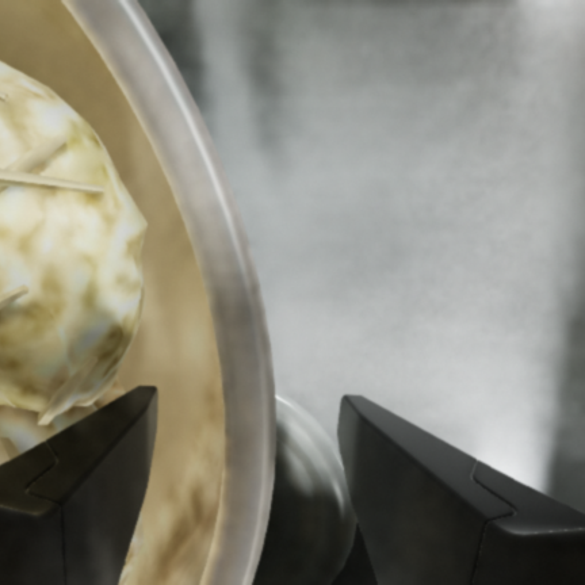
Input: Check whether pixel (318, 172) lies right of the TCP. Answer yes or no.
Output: yes
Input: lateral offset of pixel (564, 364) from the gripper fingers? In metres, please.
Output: Just about 0.097 metres to the right.
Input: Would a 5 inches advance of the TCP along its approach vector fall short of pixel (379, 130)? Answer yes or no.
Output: no
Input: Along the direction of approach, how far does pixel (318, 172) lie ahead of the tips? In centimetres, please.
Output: 5.7 centimetres or so.
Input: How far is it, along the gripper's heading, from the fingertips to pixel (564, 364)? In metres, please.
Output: Approx. 0.039 metres.
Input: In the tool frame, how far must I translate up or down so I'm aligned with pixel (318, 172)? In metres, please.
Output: You'd move 0.050 metres up.
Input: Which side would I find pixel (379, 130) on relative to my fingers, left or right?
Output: Right, I think.
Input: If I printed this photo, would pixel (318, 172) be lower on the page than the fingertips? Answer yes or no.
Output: No.
